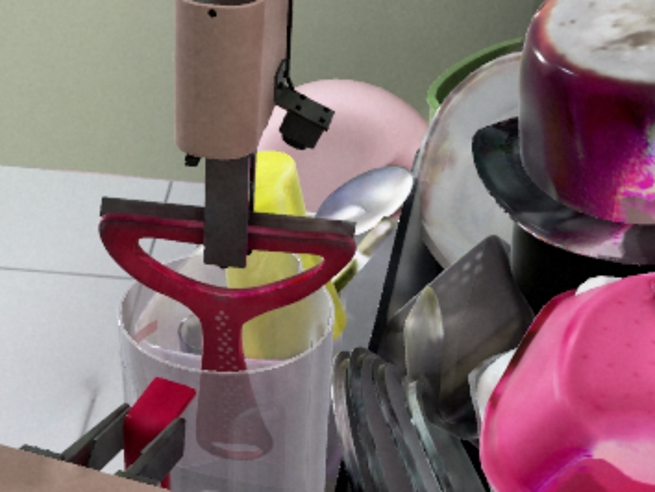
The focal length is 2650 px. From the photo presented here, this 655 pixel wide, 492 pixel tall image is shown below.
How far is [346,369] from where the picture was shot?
1.740 meters

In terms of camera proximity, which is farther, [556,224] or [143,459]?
[556,224]

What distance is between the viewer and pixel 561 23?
5.678ft

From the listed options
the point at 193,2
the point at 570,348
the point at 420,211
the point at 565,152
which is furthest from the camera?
the point at 420,211

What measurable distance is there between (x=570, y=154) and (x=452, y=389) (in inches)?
7.10

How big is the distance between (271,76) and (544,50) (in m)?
0.234

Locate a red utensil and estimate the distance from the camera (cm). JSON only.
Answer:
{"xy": [180, 219], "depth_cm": 162.8}

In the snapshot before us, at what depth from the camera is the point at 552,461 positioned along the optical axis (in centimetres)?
157.9

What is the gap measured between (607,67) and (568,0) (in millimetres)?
88

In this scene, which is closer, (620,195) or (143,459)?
(143,459)

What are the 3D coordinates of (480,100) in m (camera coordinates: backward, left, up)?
(-2.029, -0.117, 0.111)

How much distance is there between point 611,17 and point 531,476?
1.062ft

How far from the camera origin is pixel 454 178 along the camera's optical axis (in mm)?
2041

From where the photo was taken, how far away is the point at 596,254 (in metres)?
1.720

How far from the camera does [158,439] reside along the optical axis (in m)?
1.568

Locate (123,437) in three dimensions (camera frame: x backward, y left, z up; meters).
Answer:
(-1.601, 0.123, -0.115)

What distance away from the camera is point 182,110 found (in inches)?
59.67

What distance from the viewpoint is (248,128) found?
4.986ft
